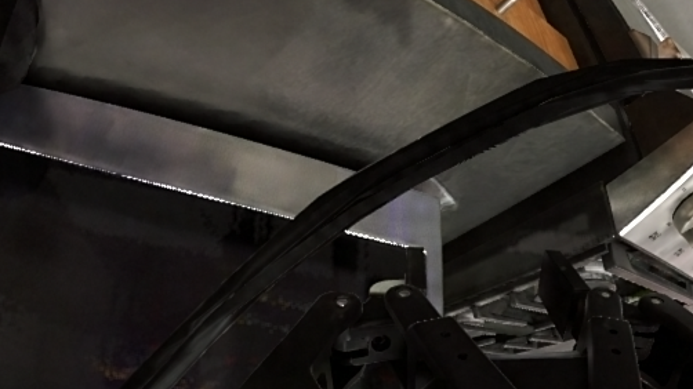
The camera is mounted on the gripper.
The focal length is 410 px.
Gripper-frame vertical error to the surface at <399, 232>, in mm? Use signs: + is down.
41
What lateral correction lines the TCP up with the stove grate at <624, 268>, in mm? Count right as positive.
161
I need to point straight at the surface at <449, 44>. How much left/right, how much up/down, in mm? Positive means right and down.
-6, -104
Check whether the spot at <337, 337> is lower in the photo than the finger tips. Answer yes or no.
yes
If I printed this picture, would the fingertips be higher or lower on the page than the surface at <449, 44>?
lower
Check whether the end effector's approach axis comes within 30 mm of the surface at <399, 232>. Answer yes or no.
no
